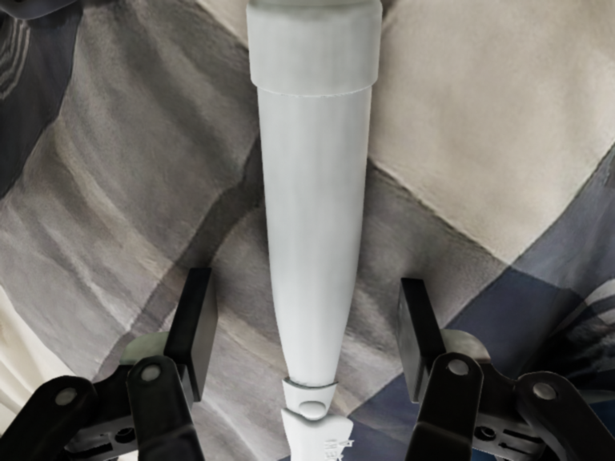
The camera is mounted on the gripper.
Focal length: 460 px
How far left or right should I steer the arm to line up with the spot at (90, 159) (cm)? 7.3 centimetres to the left
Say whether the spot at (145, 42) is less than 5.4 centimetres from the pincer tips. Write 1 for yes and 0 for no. 0
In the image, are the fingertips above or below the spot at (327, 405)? above
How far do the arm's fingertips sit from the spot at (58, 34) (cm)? 12.5 centimetres
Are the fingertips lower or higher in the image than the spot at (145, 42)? lower
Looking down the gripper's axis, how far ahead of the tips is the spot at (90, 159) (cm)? 2.0 centimetres
